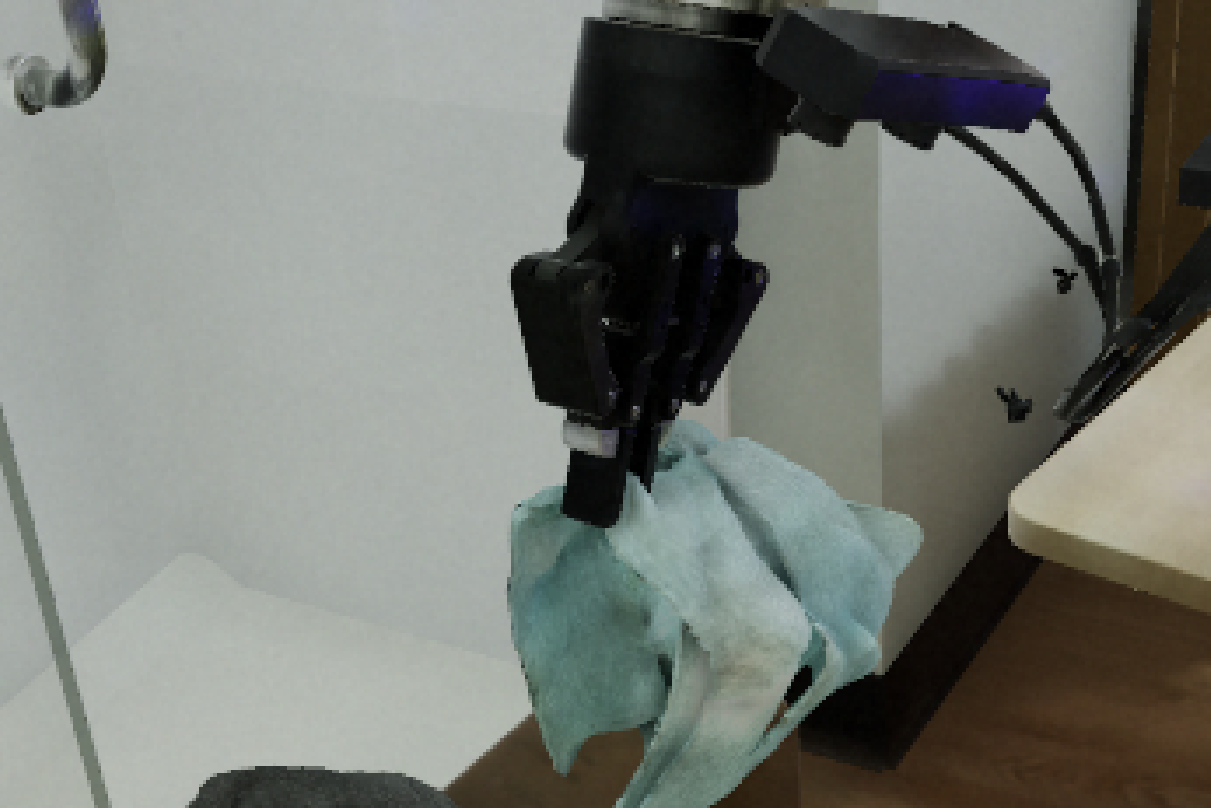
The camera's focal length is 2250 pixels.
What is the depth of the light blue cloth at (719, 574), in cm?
91.1
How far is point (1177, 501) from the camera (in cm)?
108.9
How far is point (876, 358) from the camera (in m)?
1.85
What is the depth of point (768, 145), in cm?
76.1
